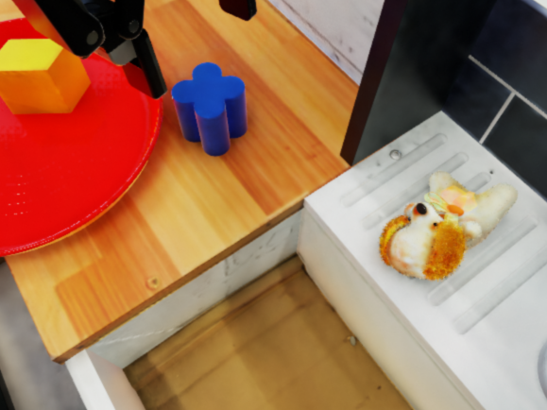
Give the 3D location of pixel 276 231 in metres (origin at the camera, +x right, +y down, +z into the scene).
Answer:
(0.002, 0.017, 0.302)

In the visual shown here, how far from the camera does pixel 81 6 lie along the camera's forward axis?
0.161 m

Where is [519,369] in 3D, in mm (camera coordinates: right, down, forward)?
(123, 82, 238)

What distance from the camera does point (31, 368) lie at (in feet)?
2.563

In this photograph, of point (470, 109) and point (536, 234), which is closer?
point (536, 234)

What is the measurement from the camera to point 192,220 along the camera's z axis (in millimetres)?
275

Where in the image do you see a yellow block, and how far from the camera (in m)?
(10, 73), 0.275 m

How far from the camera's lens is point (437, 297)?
257mm

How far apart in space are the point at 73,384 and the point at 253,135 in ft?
2.150

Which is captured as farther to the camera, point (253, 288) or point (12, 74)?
point (253, 288)

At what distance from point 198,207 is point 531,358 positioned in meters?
0.194

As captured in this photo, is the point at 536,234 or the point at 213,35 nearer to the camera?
the point at 536,234

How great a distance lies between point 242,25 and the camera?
352 millimetres

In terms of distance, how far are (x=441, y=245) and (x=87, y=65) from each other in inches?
10.38

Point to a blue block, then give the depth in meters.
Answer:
[199, 120], 0.267 meters

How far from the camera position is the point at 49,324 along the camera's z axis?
0.247m

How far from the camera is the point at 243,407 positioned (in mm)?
314

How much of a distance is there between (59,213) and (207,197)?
86 mm

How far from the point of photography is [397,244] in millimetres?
246
